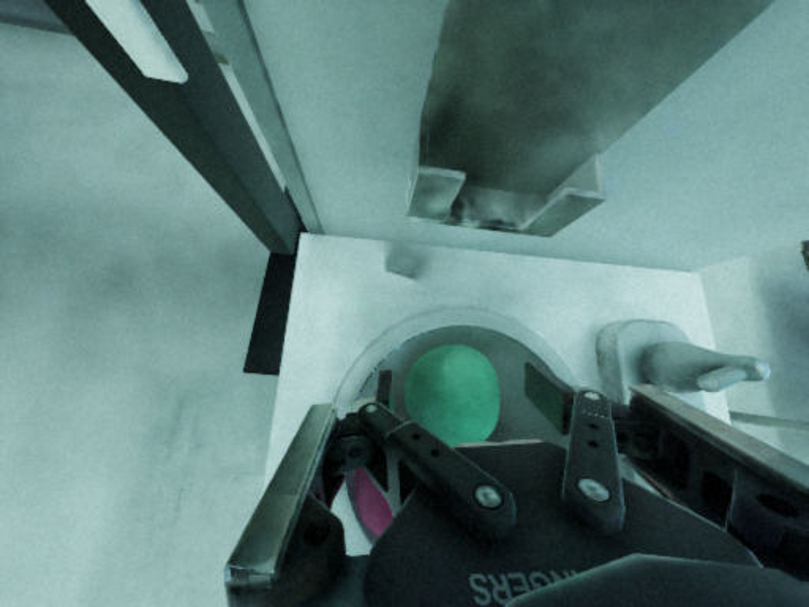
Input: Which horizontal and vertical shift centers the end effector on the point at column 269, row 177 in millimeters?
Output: Left 238 millimetres / up 194 millimetres.
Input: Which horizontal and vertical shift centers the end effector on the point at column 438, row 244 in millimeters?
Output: Left 7 millimetres / up 81 millimetres.
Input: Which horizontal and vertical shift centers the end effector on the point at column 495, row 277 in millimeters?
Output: Right 31 millimetres / up 59 millimetres.
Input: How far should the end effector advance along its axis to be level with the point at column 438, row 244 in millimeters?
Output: 32 millimetres.
